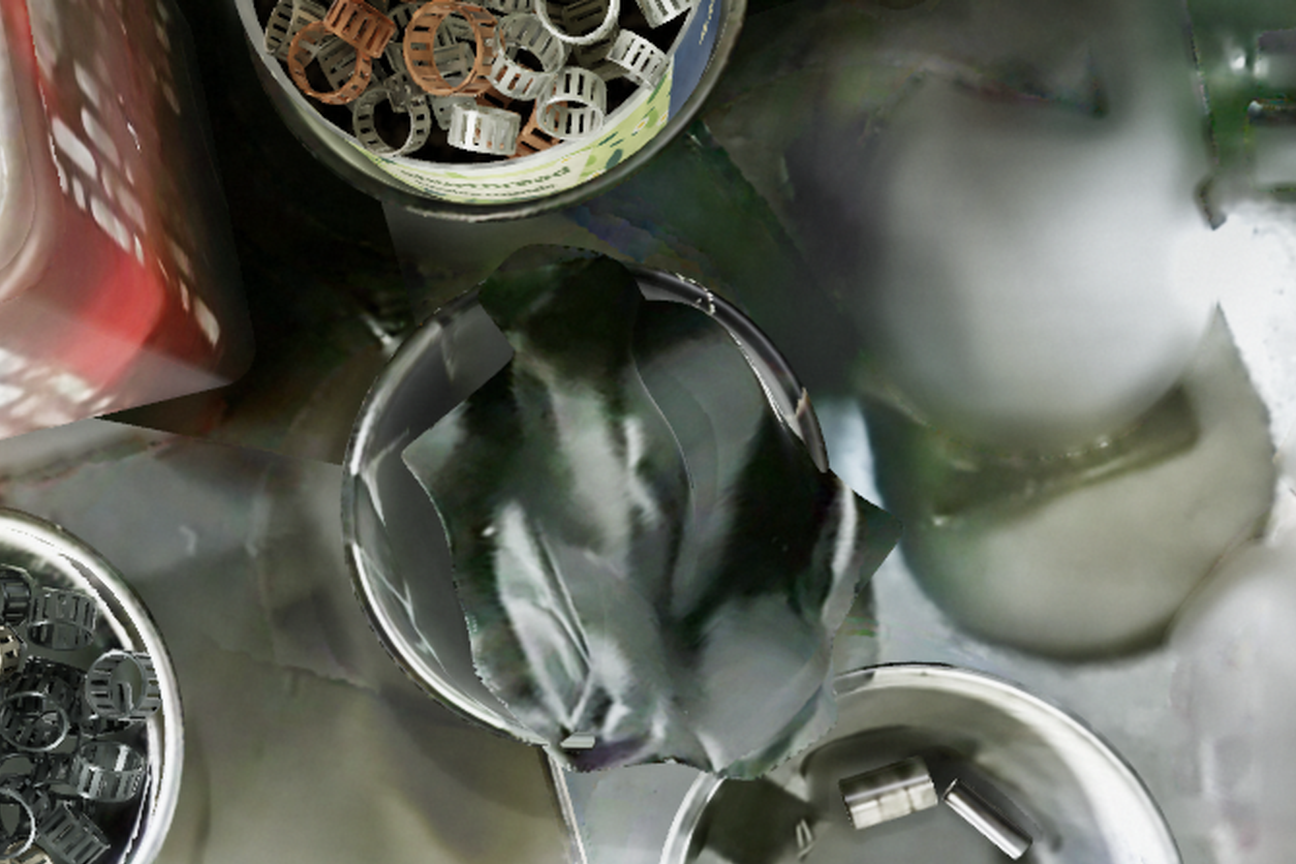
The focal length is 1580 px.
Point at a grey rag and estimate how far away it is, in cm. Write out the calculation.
Pixel: (618, 460)
Opposite edges: (490, 378), (816, 741)
Size in the image = √((816 − 490)² + (741 − 378)²) = 488 px
Real size ≈ 20.3 cm
Depth = focal length × real size / size in the image = 1580 × 20.3 / 488 = 65.7 cm
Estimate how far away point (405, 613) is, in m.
0.706
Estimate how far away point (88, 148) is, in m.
0.548
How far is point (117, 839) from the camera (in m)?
0.758
